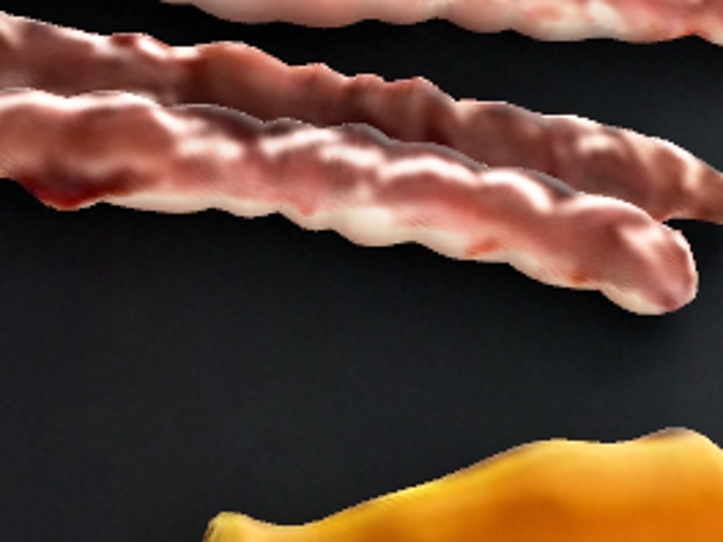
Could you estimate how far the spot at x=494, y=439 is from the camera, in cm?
43.0
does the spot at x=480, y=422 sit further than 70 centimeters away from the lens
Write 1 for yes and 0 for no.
0
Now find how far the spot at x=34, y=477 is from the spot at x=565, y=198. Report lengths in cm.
9.1
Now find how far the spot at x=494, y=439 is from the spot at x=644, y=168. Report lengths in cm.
5.2
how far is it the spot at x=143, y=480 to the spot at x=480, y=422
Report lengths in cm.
5.1
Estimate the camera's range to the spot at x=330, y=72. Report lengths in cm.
45.7
